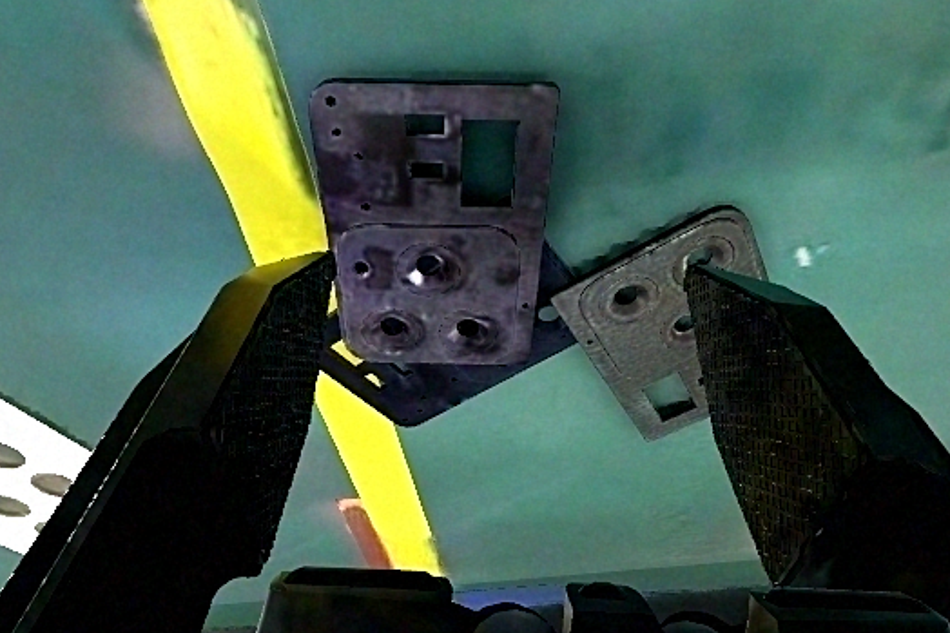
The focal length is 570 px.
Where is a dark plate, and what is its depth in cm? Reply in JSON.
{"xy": [475, 287], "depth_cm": 14.0}
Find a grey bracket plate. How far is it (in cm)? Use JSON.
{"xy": [644, 331], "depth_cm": 15.4}
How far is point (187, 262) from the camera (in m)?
0.142
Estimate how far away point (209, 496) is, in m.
0.064
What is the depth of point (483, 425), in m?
0.189
